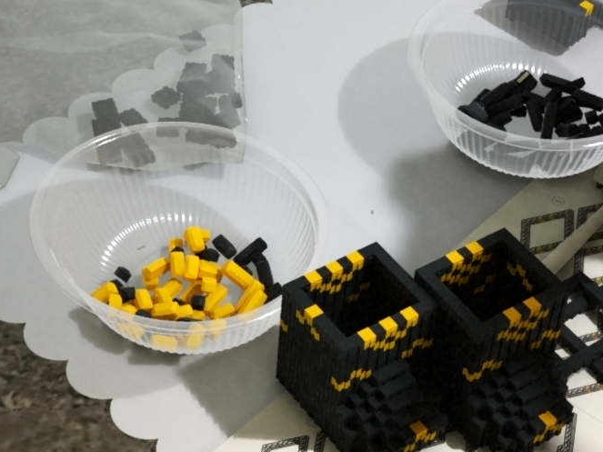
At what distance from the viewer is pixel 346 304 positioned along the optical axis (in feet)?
2.96

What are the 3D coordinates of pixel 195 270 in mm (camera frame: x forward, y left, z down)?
(954, 62, 26)

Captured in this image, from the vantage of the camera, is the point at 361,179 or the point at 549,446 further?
the point at 361,179

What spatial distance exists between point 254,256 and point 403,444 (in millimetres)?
168

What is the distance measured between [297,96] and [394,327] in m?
0.29

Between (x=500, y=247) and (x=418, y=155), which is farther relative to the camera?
(x=418, y=155)

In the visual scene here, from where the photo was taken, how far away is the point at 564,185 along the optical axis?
1047 millimetres

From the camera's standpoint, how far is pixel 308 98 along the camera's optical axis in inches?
43.15

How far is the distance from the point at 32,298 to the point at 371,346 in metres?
0.22

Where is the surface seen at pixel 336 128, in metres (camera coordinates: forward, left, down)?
(1.076, -0.023, -0.064)

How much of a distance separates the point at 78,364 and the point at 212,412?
0.270ft

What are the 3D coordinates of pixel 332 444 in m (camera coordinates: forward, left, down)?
(0.889, -0.017, 0.119)

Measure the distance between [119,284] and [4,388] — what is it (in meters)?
0.09

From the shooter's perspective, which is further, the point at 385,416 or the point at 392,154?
the point at 392,154

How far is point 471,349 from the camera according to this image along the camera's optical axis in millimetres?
855

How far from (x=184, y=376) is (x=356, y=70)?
0.968ft

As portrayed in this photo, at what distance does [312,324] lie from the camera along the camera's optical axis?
85.5 centimetres

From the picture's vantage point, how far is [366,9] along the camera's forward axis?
1169 millimetres

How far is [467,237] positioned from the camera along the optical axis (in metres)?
1.01

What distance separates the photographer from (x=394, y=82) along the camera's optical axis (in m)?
1.11

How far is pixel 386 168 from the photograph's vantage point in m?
1.05
